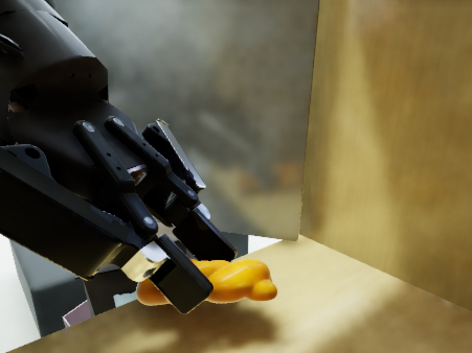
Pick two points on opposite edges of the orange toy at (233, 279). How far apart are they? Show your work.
Real span ≈ 2.0 cm
Edges: (233, 262), (233, 301)
Apparent span = 301 − 262 = 39 px
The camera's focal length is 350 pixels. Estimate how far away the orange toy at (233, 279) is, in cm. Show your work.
Depth = focal length × real span ÷ apparent span = 350 × 2.0 ÷ 39 = 17.9 cm
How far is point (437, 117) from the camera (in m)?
0.20
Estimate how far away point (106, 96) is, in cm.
21.7
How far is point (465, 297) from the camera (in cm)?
20.7
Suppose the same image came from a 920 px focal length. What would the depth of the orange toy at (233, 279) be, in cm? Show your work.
Depth = focal length × real span ÷ apparent span = 920 × 2.0 ÷ 39 = 47.2 cm
